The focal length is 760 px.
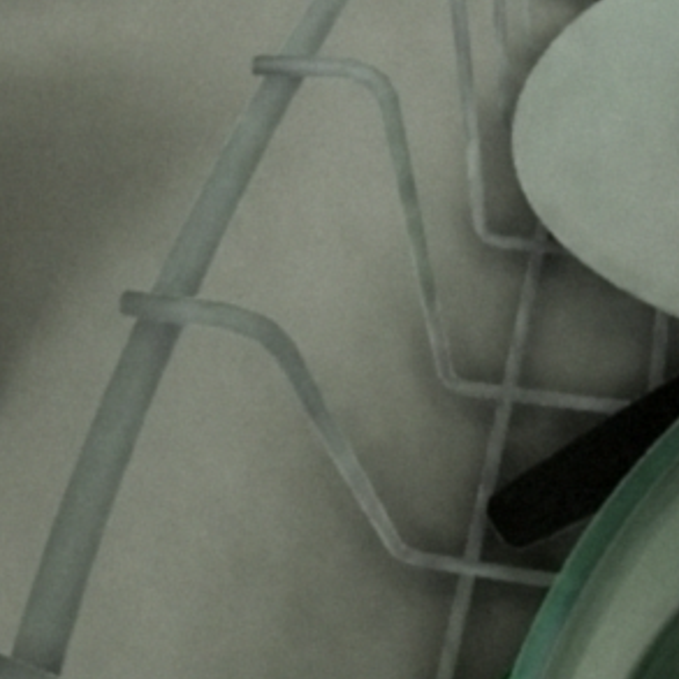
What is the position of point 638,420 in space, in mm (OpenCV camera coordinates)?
(65, 17, 156)

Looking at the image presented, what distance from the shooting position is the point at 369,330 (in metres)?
0.201

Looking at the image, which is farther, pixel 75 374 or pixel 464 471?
pixel 75 374

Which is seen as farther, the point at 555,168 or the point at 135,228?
the point at 135,228

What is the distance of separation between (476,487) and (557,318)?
5.1 centimetres

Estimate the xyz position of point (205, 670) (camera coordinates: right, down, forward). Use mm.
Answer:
(-33, 75, 162)

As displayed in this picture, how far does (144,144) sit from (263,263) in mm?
86

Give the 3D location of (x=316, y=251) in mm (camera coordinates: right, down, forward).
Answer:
(-7, -26, 221)

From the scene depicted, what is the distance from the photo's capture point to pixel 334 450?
0.110 meters

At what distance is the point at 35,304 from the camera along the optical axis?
9.48 inches

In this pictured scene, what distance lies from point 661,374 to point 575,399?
0.078 feet

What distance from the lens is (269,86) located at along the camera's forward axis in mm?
110

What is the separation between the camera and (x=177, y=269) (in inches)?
3.68

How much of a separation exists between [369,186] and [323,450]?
8.8 centimetres

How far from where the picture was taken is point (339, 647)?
0.157 metres

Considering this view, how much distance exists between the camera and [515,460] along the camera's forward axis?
17.1 centimetres

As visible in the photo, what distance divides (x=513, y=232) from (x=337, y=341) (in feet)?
0.191

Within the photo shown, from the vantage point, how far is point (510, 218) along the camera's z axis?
0.211 metres

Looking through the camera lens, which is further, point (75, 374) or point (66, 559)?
point (75, 374)

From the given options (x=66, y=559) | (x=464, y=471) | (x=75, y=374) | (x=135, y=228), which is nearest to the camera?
(x=66, y=559)

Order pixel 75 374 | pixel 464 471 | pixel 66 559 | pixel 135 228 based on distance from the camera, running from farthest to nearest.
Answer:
pixel 135 228
pixel 75 374
pixel 464 471
pixel 66 559

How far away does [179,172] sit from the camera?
257mm

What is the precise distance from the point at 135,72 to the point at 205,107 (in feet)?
0.175
